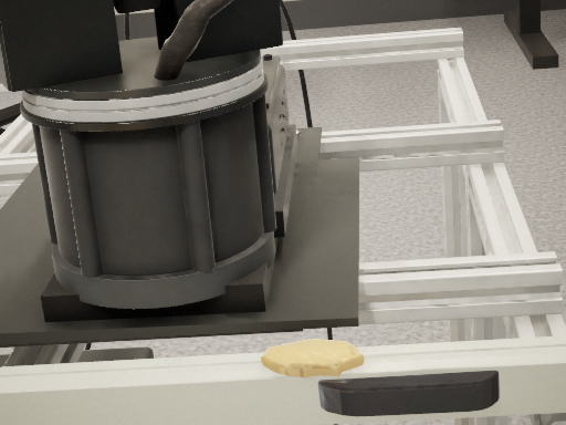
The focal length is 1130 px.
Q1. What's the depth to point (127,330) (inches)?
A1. Approx. 16.8 in.

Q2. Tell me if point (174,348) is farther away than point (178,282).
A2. Yes.

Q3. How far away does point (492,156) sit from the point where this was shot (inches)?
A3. Approx. 25.3 in.

